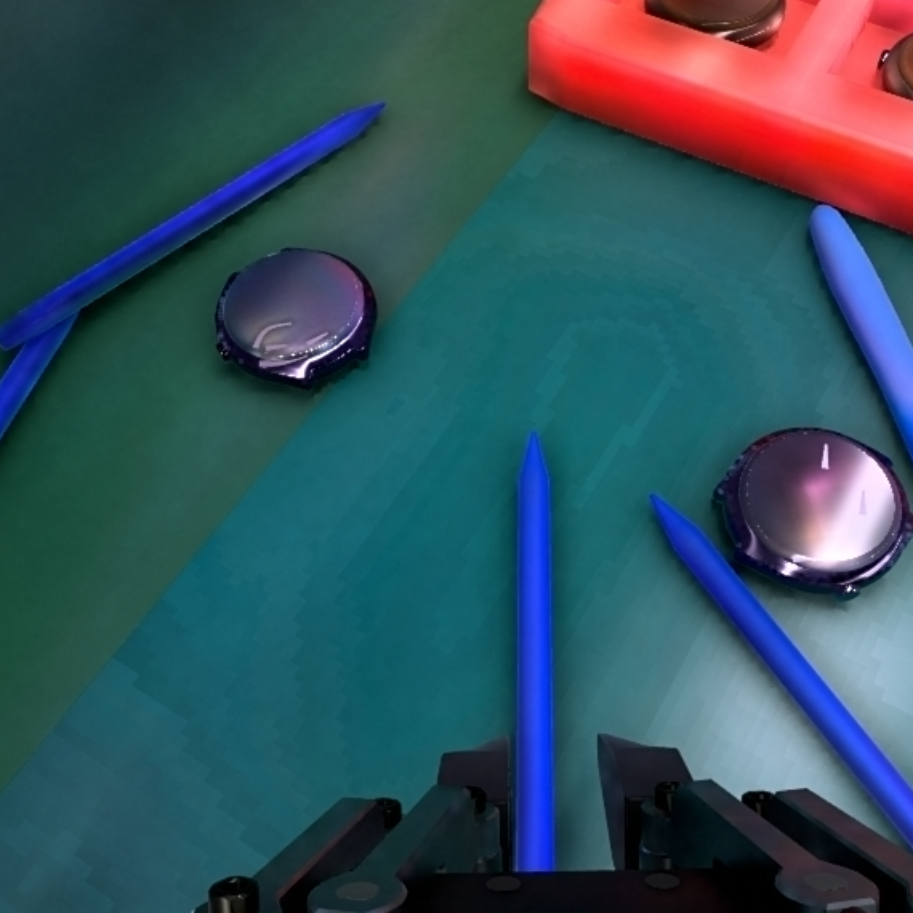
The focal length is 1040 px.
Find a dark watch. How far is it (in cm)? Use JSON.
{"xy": [827, 532], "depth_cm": 26.3}
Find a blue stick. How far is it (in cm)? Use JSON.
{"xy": [15, 391], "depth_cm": 29.8}
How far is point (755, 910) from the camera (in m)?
0.123
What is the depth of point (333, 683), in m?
0.259
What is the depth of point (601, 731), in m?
0.252
